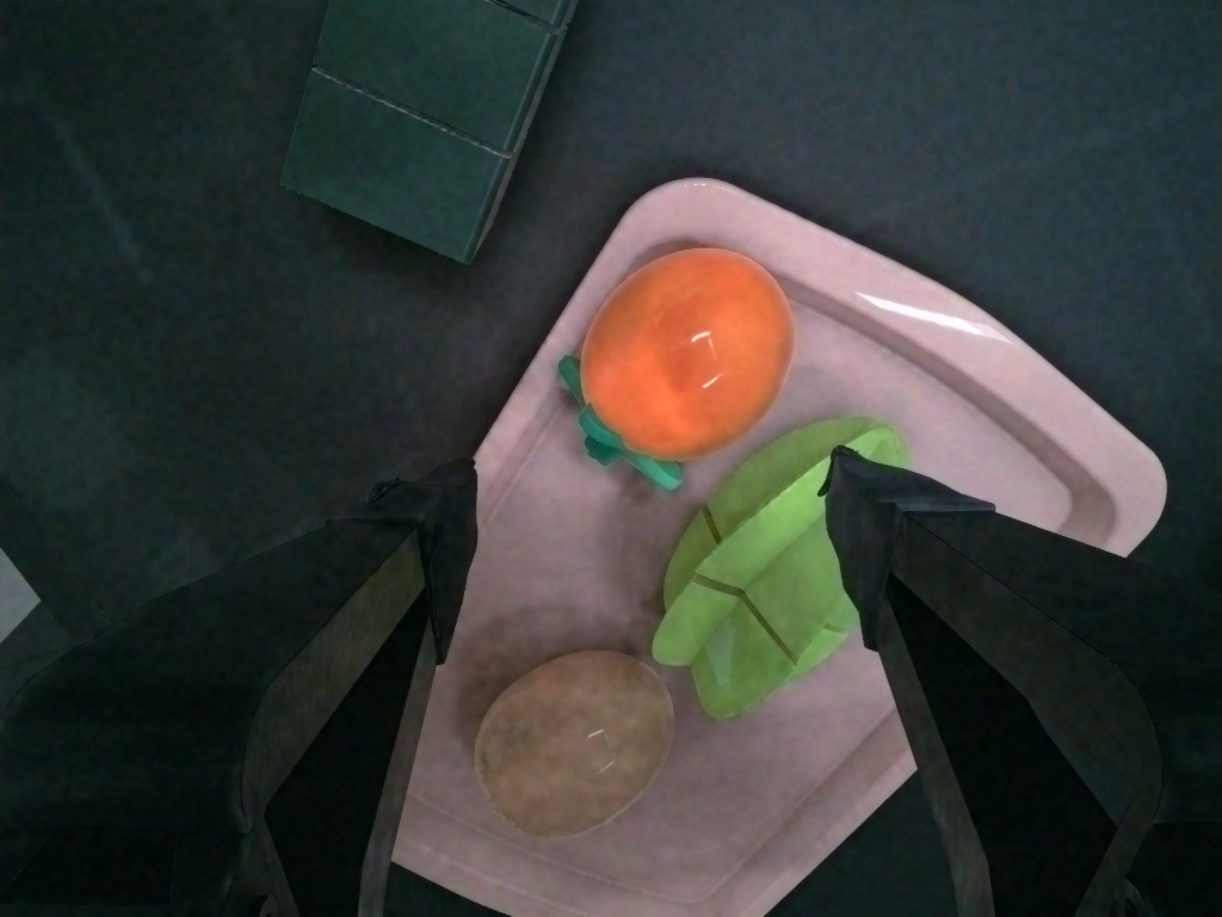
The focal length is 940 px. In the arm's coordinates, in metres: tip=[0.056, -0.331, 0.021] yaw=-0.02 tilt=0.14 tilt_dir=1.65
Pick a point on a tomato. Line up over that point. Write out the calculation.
Tomato: at (698, 330)
Going straight down, the gripper lands at: (644, 371)
Gap right in the image ≈ 0.010 m
Gap up in the image ≈ 0.008 m
Image right, in the arm's axes = (cos(yaw), sin(yaw)) = (cos(-0.02), sin(-0.02)) = (1.000, -0.020)
Image up, in the arm's axes = (-sin(yaw), cos(yaw)) = (0.020, 1.000)
Move = gap right × image right + gap up × image up = 0.010 × (1.000, -0.020) + 0.008 × (0.020, 1.000) = (0.010, 0.008) m
New position = tip + move = (0.056, -0.331) + (0.010, 0.008) = (0.066, -0.323) m
Distance to move = √(0.010² + 0.008²) = 0.013 m
Lined up before the move (within 0.02 m)? 0.013 < 0.02, so yes
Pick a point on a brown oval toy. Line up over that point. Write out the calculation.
Brown oval toy: at (593, 761)
Going straight down, the gripper lands at: (644, 371)
Gap right in the image ≈ -0.010 m
Gap up in the image ≈ -0.097 m
Image right, in the arm's axes = (cos(yaw), sin(yaw)) = (cos(-0.02), sin(-0.02)) = (1.000, -0.020)
Image up, in the arm's axes = (-sin(yaw), cos(yaw)) = (0.020, 1.000)
Move = gap right × image right + gap up × image up = -0.010 × (1.000, -0.020) + (-0.097) × (0.020, 1.000) = (-0.012, -0.097) m
New position = tip + move = (0.056, -0.331) + (-0.012, -0.097) = (0.044, -0.428) m
Distance to move = √((-0.012)² + (-0.097)²) = 0.098 m
Lined up before the move (within 0.02 m)? 0.098 ≥ 0.02, so no
